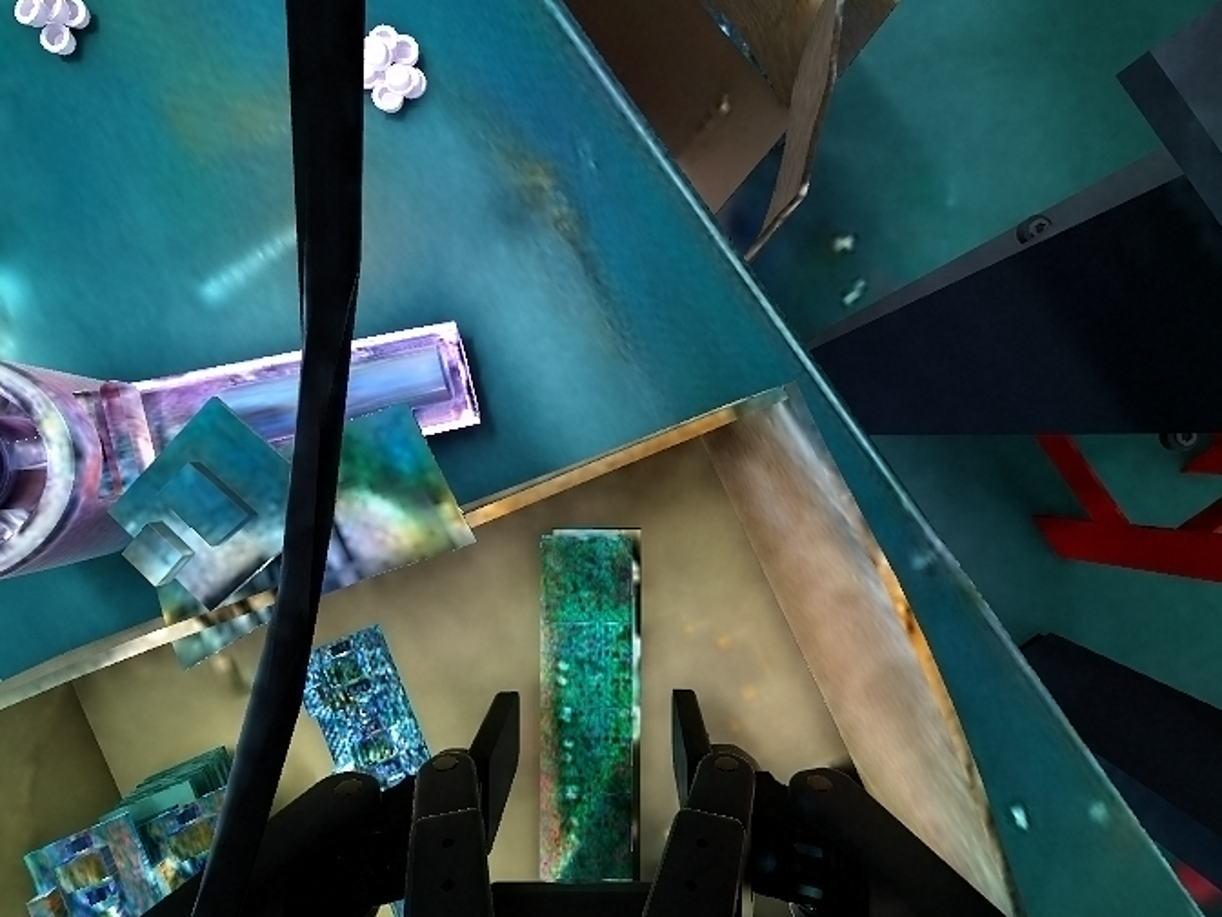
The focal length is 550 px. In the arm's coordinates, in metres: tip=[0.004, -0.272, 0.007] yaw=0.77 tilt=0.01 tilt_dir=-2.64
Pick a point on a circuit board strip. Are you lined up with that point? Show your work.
Circuit board strip: at (591, 572)
Where the gripper would land: (598, 690)
Offset right in the picture ≈ -0.002 m
Offset up in the picture ≈ 0.040 m
Picture right, in the arm's axes = (cos(yaw), sin(yaw)) = (cos(0.77), sin(0.77)) = (0.718, 0.696)
Picture up, in the arm's axes = (-sin(yaw), cos(yaw)) = (-0.696, 0.718)
Move = offset right × picture right + offset up × picture up = -0.002 × (0.718, 0.696) + 0.040 × (-0.696, 0.718) = (-0.029, 0.027) m
New position = tip + move = (0.004, -0.272) + (-0.029, 0.027) = (-0.025, -0.245) m
Length of the move = √((-0.029)² + 0.027²) = 0.040 m
Lined up (within 0.02 m)? 0.040 ≥ 0.02, so no
